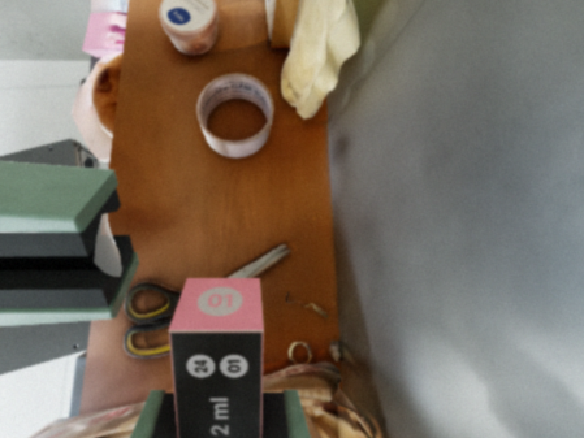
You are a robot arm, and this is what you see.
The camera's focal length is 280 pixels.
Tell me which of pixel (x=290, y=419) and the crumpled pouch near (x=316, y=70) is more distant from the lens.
The crumpled pouch near (x=316, y=70) is more distant.

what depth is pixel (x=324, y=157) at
Around 36.1 cm.

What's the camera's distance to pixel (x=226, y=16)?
36.1 cm.

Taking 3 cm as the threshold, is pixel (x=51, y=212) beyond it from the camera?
Yes.

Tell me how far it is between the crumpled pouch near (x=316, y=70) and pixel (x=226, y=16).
Around 21.8 cm.

